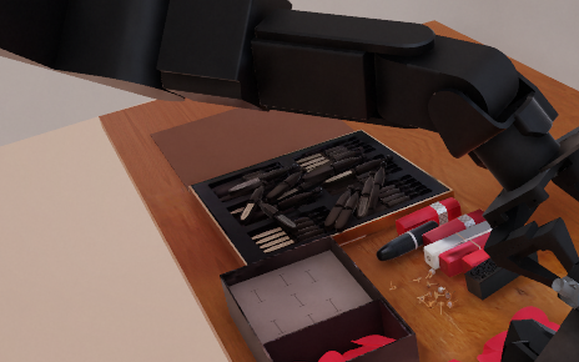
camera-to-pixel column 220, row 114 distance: 54.2 inches.
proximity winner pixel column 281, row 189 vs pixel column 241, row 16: Pixel column 241, row 16.
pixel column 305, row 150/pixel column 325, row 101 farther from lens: Pixel column 305, row 150.
